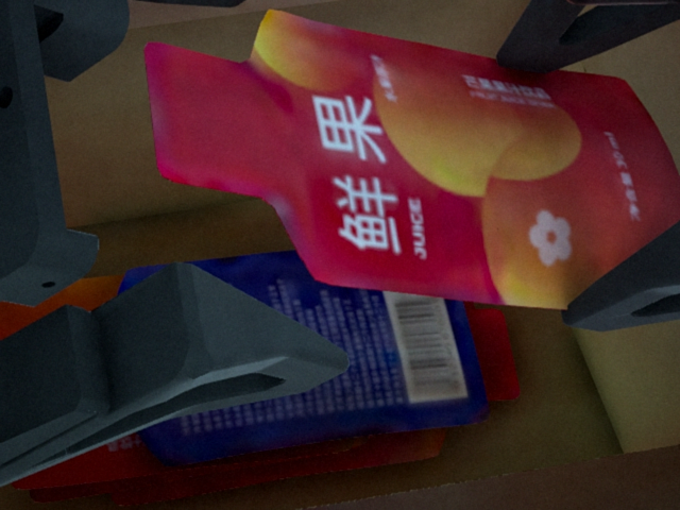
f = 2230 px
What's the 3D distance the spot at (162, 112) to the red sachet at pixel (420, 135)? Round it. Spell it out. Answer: six centimetres
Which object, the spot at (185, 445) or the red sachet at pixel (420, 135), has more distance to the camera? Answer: the spot at (185, 445)
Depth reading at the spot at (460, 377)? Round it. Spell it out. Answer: seventy centimetres
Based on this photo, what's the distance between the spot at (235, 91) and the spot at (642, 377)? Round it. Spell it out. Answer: twenty-six centimetres
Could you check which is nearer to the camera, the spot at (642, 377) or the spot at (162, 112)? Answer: the spot at (162, 112)
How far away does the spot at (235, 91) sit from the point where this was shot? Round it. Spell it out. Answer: forty-six centimetres
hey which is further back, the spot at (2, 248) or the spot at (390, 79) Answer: the spot at (390, 79)
